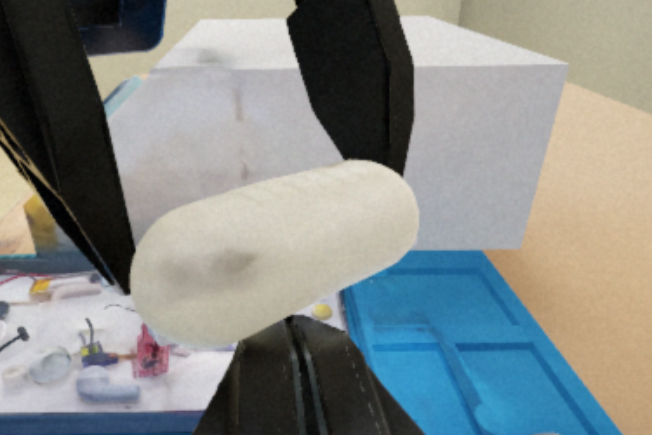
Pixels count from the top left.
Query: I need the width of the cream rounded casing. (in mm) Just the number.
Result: 23
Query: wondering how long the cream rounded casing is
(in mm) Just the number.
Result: 52
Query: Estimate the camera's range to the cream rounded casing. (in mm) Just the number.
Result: 75
